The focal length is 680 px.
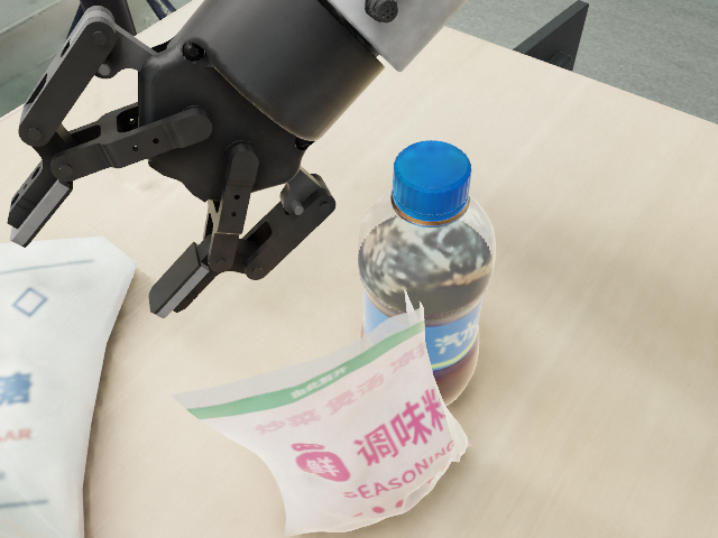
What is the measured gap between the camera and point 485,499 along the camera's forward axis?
1.105 feet

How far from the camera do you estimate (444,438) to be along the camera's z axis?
27.4 centimetres

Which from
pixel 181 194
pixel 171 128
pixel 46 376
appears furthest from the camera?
pixel 181 194

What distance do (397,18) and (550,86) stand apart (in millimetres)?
320

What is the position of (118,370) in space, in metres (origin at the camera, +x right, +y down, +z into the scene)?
(-0.137, 0.058, 0.389)

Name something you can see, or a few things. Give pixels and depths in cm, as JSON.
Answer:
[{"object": "small white packet", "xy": [390, 437], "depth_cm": 26.2}]

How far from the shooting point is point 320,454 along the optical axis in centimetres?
25.7

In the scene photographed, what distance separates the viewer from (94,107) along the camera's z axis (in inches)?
21.43

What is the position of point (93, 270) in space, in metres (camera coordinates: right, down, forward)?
(-0.155, 0.001, 0.401)

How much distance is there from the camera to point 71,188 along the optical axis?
29.4cm

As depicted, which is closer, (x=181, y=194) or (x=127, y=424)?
(x=127, y=424)

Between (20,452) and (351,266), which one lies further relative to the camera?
(351,266)

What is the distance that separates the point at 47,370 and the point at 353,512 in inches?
7.23

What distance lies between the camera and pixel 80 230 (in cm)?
45.9

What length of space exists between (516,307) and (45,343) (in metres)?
0.27

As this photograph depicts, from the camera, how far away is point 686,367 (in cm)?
38.1

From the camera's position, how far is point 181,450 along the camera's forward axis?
357 mm
